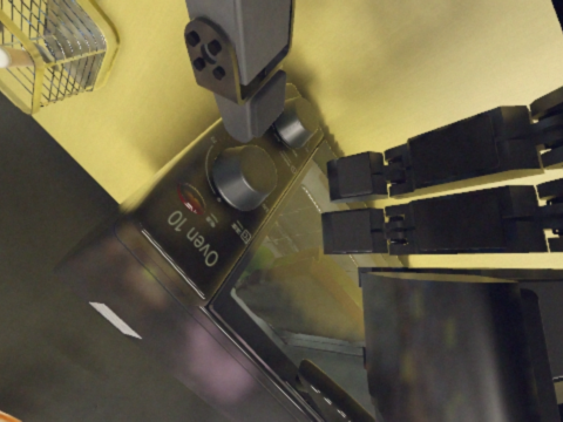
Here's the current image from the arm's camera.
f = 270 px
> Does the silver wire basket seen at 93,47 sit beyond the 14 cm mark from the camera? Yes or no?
yes
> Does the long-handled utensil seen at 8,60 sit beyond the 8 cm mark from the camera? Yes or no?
yes
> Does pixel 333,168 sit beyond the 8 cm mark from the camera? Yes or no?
yes
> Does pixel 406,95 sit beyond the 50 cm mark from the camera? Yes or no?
no
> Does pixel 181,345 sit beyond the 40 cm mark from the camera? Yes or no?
no
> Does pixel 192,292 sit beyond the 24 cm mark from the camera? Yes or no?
no
